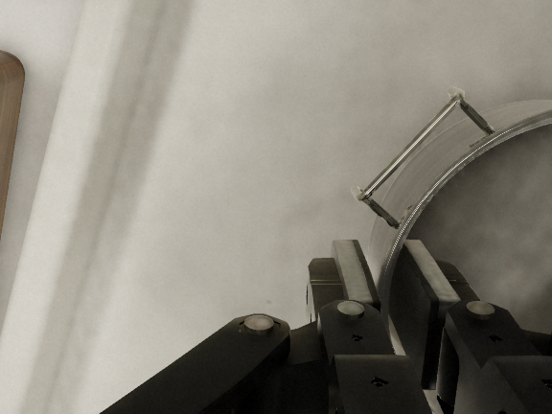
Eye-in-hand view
Question: What depth does the camera see the spot at (291, 201) at (inches)?
Answer: 8.2 in.

Question: Which lies at the greater depth: the spot at (175, 332) or the spot at (117, 35)?
Answer: The spot at (175, 332).

Question: Compute the depth of the spot at (218, 86) in camera coordinates. Give it in inches.
Answer: 7.7 in.

Question: i need the depth for the spot at (169, 30)
Give it in inches.
Answer: 7.4 in.

Question: What's the camera depth reading for the spot at (261, 166) (inches)?
Answer: 8.1 in.

Question: Find the depth of the spot at (425, 82). Give it in inches.
Answer: 7.8 in.

